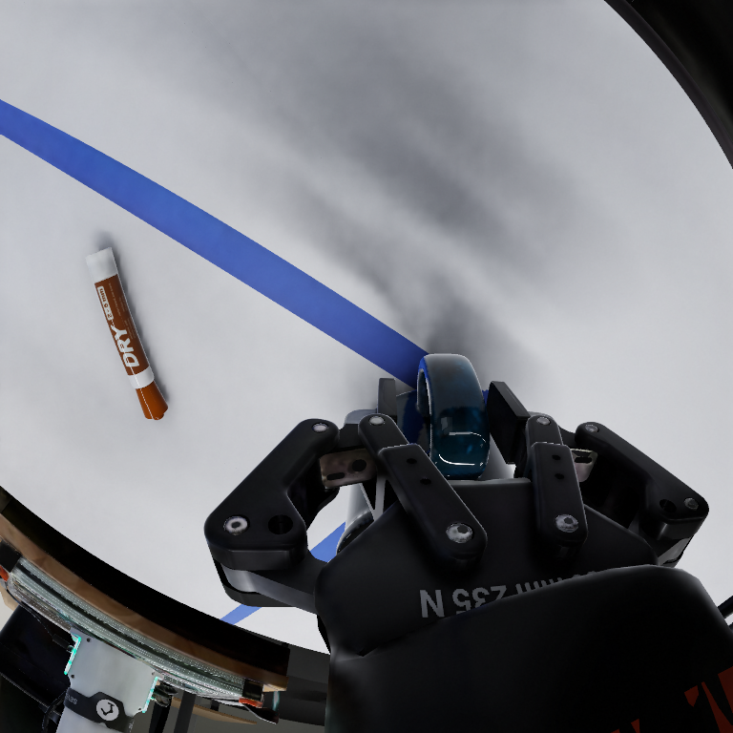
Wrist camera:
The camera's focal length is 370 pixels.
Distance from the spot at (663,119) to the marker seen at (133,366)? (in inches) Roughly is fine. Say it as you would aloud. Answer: Fourteen inches.
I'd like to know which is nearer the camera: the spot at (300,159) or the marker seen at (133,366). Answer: The spot at (300,159).
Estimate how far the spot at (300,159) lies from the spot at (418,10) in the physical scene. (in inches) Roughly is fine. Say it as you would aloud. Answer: Four inches.
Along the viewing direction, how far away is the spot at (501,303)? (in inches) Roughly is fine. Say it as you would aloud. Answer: Eight inches.
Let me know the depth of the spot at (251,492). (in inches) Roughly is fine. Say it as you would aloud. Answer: Three inches.
